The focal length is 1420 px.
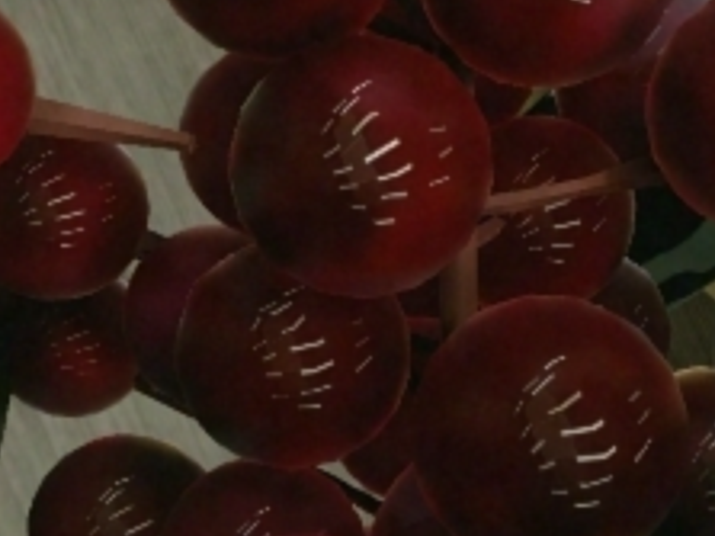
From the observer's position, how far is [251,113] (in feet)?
0.348

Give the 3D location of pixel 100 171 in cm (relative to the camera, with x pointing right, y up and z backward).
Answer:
(-2.4, 0.9, -13.4)

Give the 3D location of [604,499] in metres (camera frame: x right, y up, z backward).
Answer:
(0.018, -0.016, -0.102)

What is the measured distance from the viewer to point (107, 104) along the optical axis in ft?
1.217

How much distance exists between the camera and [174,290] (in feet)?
0.439

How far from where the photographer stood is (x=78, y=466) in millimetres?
140

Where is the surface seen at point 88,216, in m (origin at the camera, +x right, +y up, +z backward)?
(-0.025, 0.005, -0.133)

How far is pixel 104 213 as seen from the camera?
0.440ft

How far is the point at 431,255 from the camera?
0.106 metres

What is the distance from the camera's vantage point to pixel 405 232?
0.103 m

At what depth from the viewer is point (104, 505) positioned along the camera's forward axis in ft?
0.447

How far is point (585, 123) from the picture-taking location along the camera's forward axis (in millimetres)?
135
